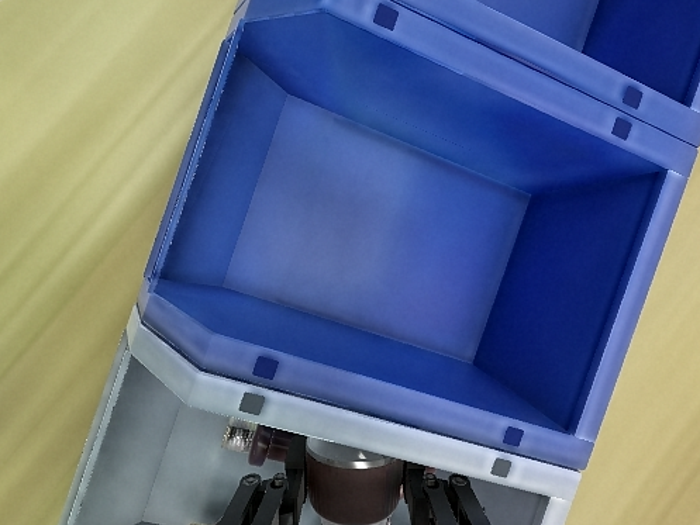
Depth to the blue bin seen at 430,251, please. Roughly is fine.
8 inches.
To point the jaws dead-on at the blue bin seen at 430,251, how much should they move horizontally and vertically in the gripper's own frame? Roughly is fine.
2 inches to the right and 3 inches up.
